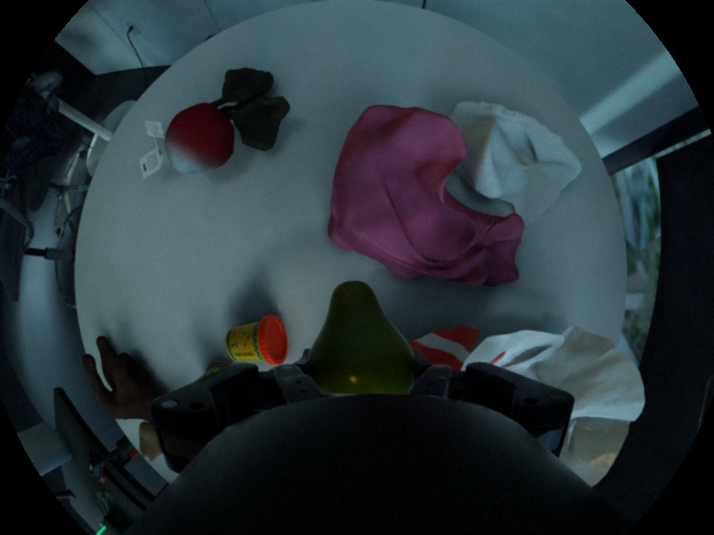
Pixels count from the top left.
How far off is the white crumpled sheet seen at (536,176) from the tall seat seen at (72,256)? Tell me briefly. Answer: Roughly 163.1 centimeters in a straight line.
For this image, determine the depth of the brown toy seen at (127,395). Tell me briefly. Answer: Estimated at 21.8 centimeters.
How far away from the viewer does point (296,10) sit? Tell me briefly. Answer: 31.1 centimeters or so.
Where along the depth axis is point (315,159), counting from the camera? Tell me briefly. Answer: Around 29.2 centimeters.
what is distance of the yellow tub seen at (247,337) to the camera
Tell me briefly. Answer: About 23.9 centimeters from the camera.
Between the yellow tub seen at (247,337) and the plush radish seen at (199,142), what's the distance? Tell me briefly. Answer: roughly 20.1 centimeters
